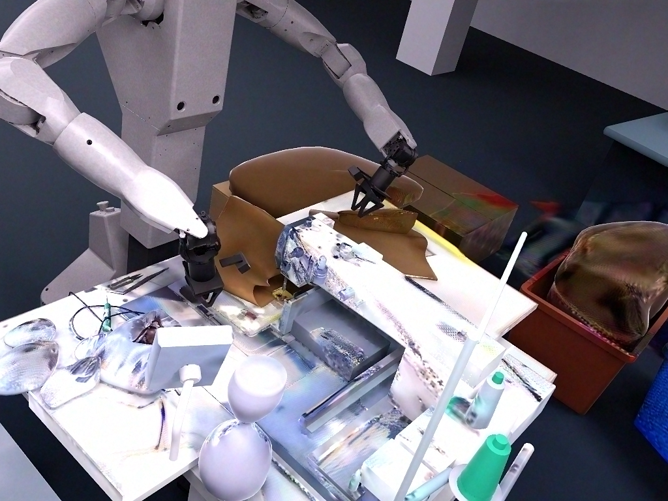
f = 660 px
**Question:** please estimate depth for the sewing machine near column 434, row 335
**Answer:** I'd say 4.6 feet.

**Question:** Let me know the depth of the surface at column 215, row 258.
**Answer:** Looks like 5.7 feet.

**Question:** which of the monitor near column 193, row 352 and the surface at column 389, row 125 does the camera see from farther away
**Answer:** It would be the surface at column 389, row 125.

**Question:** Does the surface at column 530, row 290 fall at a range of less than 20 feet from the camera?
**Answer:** yes

